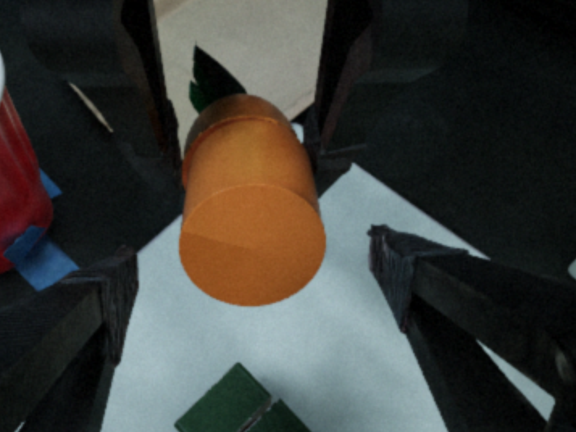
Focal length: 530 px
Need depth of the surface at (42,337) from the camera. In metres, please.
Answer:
0.084 m
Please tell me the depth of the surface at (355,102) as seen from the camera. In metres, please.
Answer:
0.141 m
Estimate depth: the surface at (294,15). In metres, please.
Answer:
0.388 m
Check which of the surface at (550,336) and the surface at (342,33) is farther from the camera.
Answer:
the surface at (342,33)
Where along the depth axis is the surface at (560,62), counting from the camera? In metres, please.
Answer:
0.382 m
